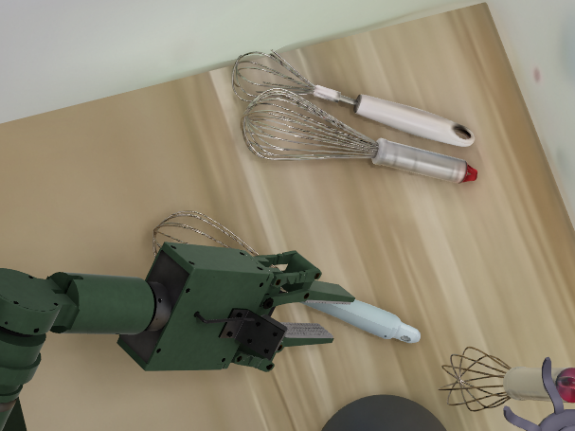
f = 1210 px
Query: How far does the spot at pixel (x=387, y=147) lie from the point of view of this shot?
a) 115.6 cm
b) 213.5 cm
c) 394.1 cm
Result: a)
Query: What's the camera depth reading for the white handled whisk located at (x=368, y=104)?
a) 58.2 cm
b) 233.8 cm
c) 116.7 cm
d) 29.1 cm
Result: c)
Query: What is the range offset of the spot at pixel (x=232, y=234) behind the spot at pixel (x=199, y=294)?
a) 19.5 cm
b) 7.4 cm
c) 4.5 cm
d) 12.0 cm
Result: a)
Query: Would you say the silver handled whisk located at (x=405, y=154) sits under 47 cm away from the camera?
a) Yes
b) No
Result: b)
